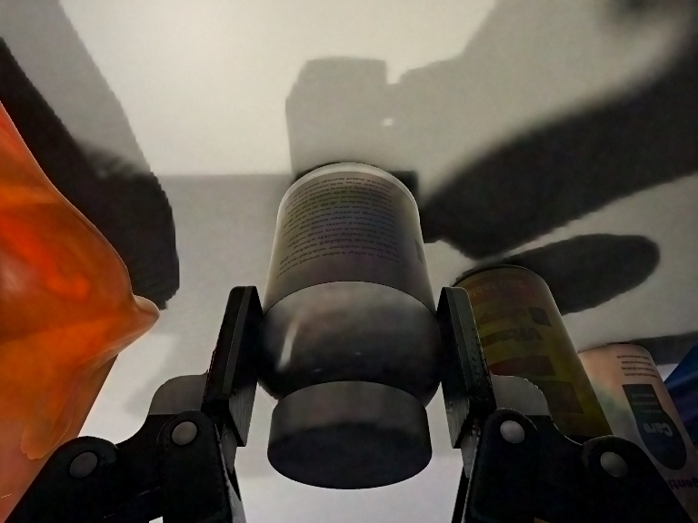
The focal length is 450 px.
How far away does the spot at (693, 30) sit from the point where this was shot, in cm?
13.4 cm

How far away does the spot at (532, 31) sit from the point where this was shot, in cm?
13.4 cm

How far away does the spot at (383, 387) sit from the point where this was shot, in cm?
10.6 cm

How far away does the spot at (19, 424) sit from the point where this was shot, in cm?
16.3 cm

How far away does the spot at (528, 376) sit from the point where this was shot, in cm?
15.8 cm

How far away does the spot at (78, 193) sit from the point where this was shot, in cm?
17.6 cm

